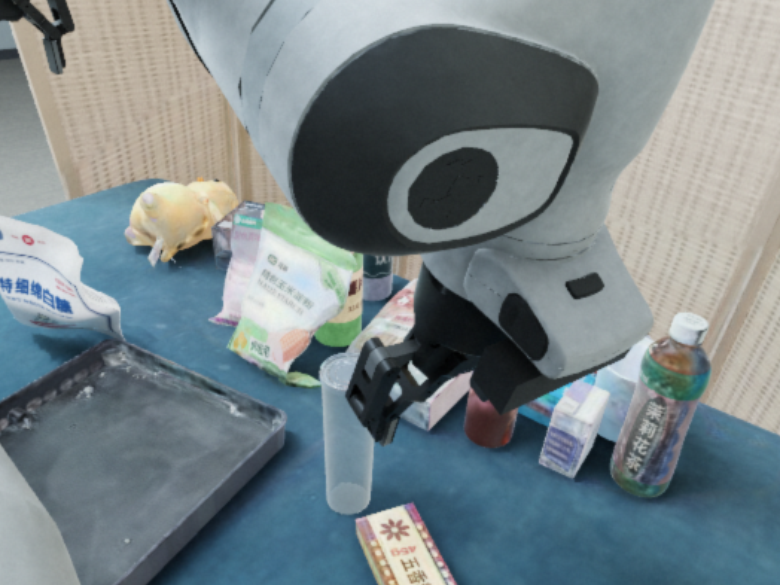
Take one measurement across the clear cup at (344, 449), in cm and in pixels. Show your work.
Real span ~ 4.5 cm
Endpoints: (324, 450), (373, 448)
Span in pixels = sqrt((373 - 324)**2 + (450 - 448)**2) = 49 px
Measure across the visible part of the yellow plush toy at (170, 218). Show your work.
Real span ~ 19.3 cm
Endpoints: (131, 244), (226, 183)
Span in pixels = sqrt((226 - 131)**2 + (244 - 183)**2) = 113 px
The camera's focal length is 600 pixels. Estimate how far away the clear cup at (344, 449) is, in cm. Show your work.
Distance = focal length * real span / span in pixels = 600 * 4.5 / 49 = 55.1 cm
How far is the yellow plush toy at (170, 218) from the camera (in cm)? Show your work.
Distance = focal length * real span / span in pixels = 600 * 19.3 / 113 = 102.5 cm
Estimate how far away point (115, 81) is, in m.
1.22
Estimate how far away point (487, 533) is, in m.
0.58
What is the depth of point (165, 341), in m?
0.80
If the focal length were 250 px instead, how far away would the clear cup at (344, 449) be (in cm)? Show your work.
Distance = focal length * real span / span in pixels = 250 * 4.5 / 49 = 23.0 cm
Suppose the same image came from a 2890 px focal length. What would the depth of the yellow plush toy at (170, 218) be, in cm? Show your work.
Distance = focal length * real span / span in pixels = 2890 * 19.3 / 113 = 493.6 cm
